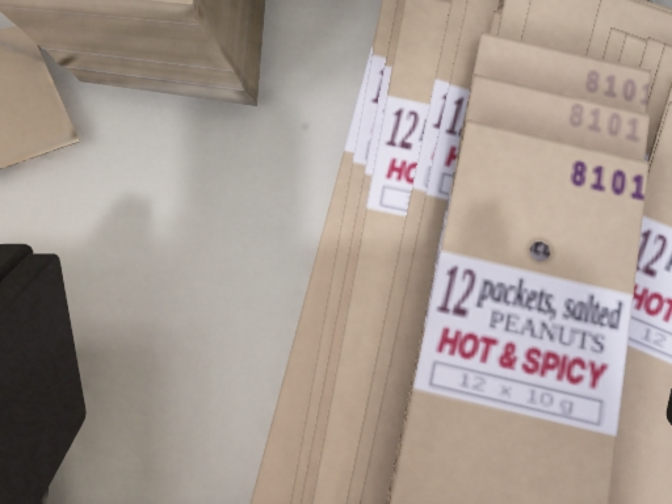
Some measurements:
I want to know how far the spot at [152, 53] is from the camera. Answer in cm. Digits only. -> 15.8
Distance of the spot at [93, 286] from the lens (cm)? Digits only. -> 16.5
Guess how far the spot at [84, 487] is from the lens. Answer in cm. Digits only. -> 15.4
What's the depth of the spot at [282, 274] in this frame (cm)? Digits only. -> 17.0
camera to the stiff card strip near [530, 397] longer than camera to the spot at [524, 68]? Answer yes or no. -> no
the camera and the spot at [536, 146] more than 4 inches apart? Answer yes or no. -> yes
